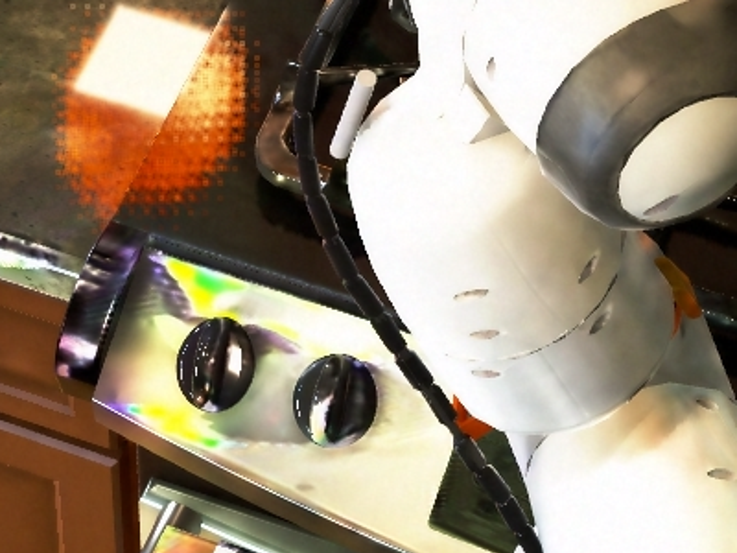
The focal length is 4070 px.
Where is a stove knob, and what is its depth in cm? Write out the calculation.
Pixel: (345, 393)
Edge pixels: (335, 353), (335, 447)
Apparent size = 447 − 353 = 94 px
Physical size ≈ 5.6 cm
Depth = focal length × physical size / apparent size = 4070 × 5.6 / 94 = 242.5 cm
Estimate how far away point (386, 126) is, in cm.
176.0
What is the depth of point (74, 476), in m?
2.627
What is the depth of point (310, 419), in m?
2.345
